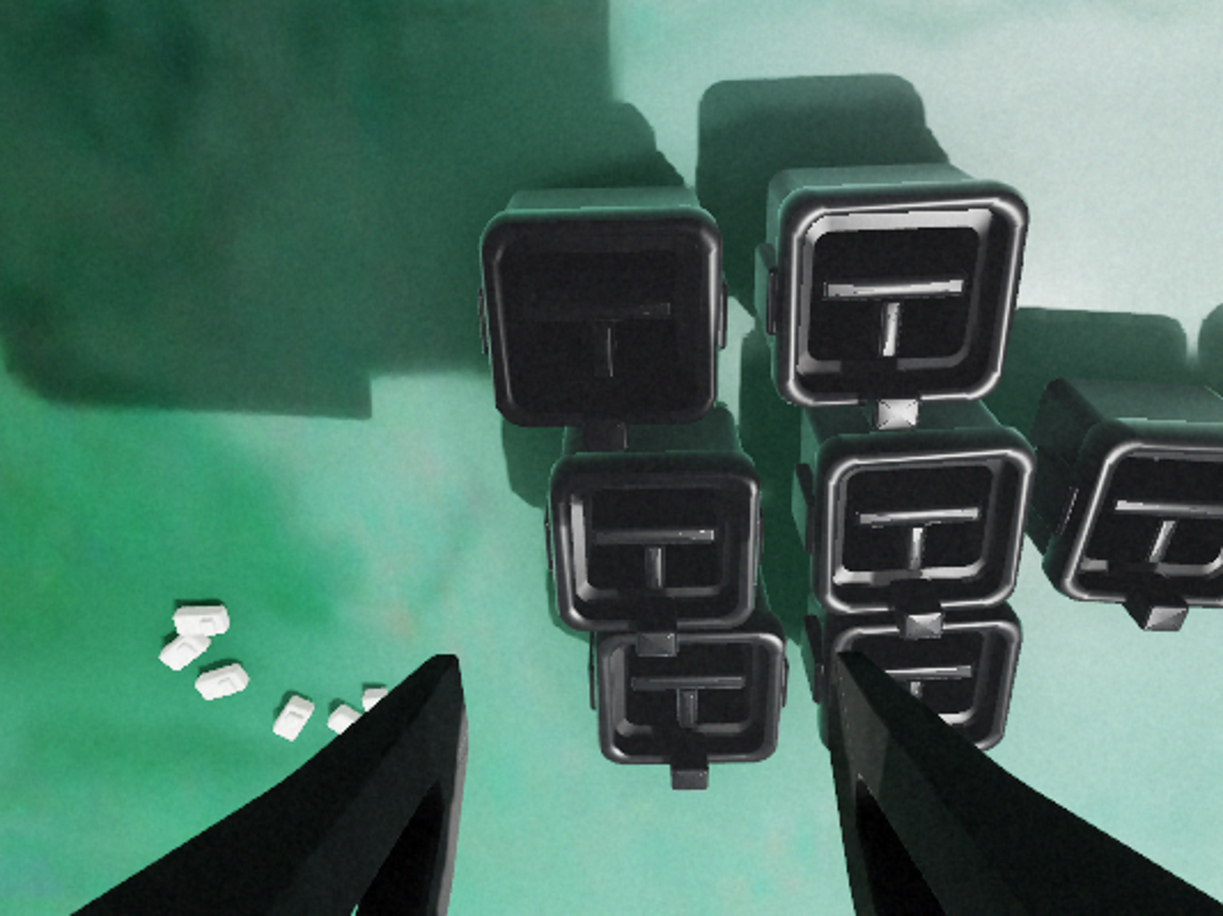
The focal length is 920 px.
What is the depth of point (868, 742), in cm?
9.3
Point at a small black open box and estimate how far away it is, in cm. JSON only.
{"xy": [634, 350], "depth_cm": 13.4}
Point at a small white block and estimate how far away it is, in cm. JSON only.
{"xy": [184, 618], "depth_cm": 16.5}
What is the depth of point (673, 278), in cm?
13.0
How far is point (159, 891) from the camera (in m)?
0.062
